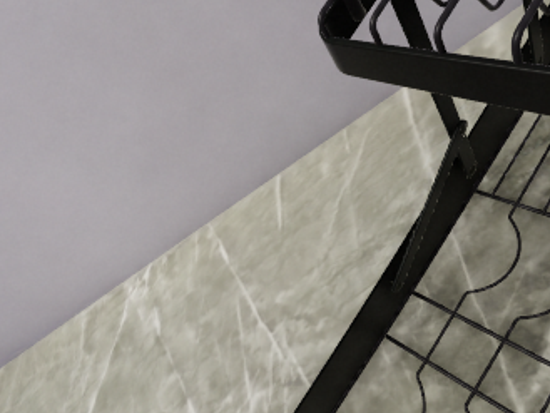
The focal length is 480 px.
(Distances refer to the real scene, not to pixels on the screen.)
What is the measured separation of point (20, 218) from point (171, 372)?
0.20m

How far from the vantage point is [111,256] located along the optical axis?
51.7 cm

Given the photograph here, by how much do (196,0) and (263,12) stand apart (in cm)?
5.3

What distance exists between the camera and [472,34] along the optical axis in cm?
45.3

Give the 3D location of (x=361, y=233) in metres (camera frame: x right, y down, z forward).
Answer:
(0.075, 0.023, 0.423)

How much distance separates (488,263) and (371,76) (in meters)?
0.24

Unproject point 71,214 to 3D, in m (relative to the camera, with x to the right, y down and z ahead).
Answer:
(-0.197, 0.008, 0.460)

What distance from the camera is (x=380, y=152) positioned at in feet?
1.48

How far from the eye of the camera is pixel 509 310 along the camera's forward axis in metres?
0.34

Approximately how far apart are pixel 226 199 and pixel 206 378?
7.06 inches

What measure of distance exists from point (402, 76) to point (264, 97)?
0.28 metres

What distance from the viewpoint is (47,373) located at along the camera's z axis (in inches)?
21.52

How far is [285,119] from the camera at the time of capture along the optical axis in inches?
17.98

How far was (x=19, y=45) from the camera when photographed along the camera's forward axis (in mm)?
338

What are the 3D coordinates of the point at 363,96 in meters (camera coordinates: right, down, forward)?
(0.084, -0.105, 0.466)

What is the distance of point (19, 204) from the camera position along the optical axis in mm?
434

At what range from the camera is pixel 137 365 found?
1.588 ft

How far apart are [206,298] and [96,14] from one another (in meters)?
0.27
